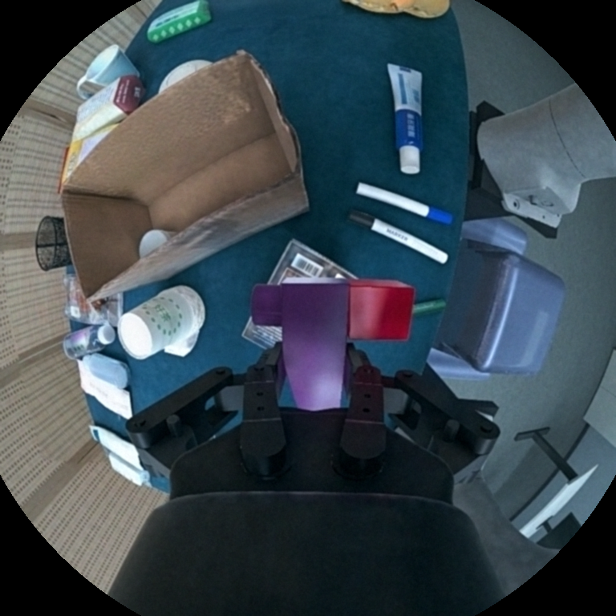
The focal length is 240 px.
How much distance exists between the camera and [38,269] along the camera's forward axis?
0.529 m

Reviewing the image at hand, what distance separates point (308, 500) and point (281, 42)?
0.492 m

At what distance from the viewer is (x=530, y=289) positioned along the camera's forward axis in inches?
10.59

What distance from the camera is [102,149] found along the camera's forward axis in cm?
13.3

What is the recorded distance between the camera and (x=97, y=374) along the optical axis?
1.054 ft

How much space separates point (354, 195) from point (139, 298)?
36.1 centimetres

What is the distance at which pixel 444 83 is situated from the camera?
22.2cm

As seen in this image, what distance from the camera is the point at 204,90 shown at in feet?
0.448

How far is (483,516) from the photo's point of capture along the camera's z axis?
142 millimetres

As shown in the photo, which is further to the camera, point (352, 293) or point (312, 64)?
point (312, 64)

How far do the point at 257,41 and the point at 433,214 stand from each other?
15.97 inches

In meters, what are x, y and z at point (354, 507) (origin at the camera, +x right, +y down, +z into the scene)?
(0.006, 0.025, 0.022)

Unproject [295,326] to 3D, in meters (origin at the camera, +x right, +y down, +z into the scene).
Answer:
(-0.007, 0.010, 0.132)

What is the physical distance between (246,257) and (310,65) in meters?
0.317

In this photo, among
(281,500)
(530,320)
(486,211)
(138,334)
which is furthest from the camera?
(486,211)

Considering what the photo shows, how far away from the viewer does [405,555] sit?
15mm

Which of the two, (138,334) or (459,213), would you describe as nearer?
(138,334)

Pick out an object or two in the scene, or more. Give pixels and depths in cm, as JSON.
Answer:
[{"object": "clear bottle", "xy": [87, 342], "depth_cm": 29.8}, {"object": "brown cardboard box", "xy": [216, 133], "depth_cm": 21.2}, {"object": "black mesh container", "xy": [61, 220], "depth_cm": 21.9}, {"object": "white marker", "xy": [403, 238], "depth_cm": 27.8}]
